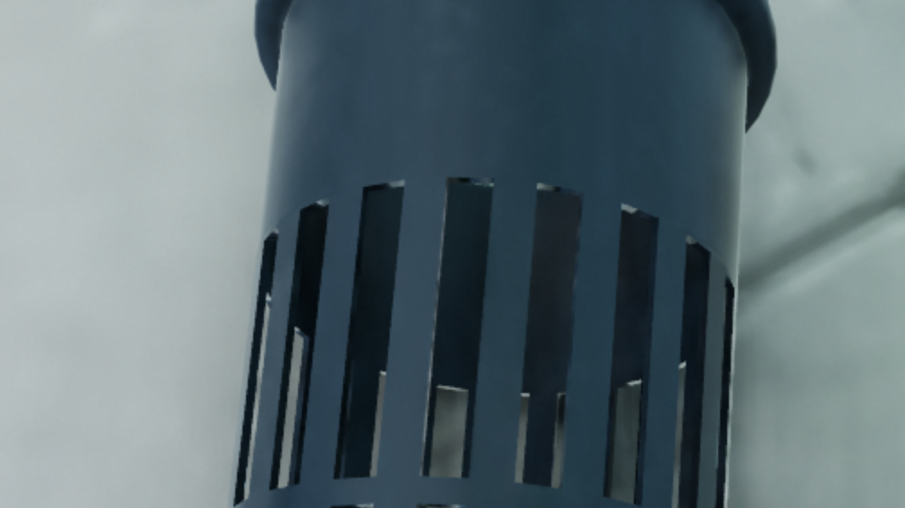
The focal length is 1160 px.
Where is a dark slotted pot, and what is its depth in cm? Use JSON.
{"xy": [532, 72], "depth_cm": 14.0}
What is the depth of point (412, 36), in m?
0.143
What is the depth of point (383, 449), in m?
0.125
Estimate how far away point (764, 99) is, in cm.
18.1
